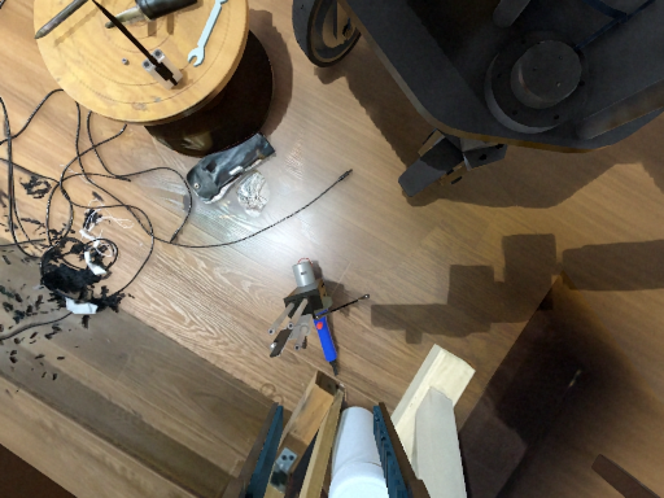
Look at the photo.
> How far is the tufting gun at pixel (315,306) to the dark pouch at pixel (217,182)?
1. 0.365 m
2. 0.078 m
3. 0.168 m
1. 0.365 m
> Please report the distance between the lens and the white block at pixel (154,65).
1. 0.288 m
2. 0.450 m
1. 0.288 m
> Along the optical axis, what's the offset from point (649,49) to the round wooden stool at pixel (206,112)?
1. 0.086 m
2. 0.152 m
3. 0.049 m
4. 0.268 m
4. 0.268 m
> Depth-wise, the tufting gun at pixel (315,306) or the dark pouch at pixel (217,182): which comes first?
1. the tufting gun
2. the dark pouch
1. the tufting gun
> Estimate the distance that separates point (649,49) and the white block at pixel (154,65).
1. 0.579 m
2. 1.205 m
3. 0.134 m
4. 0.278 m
1. 0.579 m
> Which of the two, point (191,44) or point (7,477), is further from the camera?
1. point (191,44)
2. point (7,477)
2. point (7,477)
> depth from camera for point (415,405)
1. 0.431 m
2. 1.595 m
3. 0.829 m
1. 0.431 m
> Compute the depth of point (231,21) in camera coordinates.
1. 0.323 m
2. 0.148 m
1. 0.323 m
